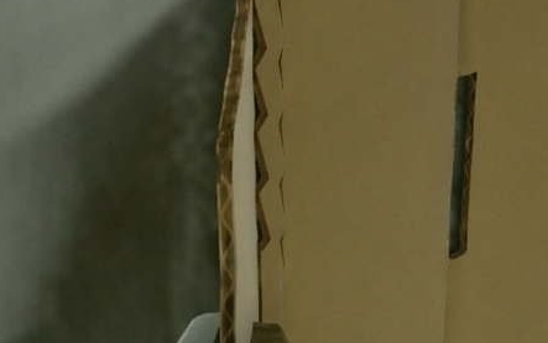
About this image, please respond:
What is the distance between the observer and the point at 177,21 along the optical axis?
0.161 meters

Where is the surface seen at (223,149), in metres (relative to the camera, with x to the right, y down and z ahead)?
(-0.004, -0.002, 0.105)

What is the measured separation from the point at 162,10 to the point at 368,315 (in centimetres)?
5.5

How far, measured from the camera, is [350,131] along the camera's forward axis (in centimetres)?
17.3

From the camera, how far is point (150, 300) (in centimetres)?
17.1

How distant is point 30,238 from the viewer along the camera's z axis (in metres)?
0.153

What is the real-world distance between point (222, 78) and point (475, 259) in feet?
0.222

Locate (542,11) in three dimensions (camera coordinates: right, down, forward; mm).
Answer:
(41, -25, 215)

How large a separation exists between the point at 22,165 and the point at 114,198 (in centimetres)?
1.5

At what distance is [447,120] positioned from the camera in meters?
0.201

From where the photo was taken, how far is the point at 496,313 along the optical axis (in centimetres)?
23.0

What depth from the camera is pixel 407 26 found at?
0.598 feet

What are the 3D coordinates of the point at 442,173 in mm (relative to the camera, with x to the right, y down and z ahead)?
(25, 0, 204)

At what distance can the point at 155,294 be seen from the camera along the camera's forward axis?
0.562 feet

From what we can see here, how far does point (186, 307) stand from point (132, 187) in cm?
2.1

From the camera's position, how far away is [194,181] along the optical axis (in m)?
0.171
